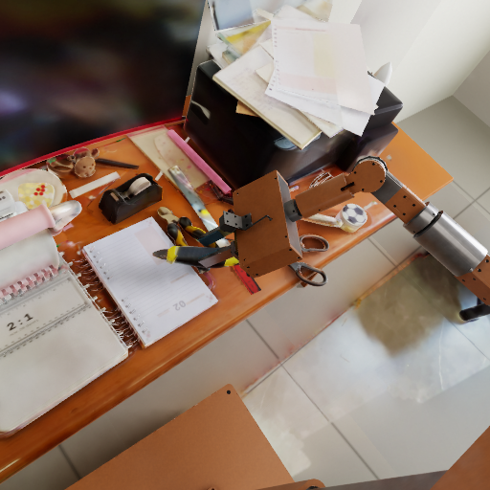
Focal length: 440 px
### 0.08 metres: is the black tape dispenser at (x=117, y=201) wider than that? Format: JSON
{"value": false}

### From end to end, how long is the black tape dispenser at (x=117, y=201), in meters? Format: JSON
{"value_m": 0.120}

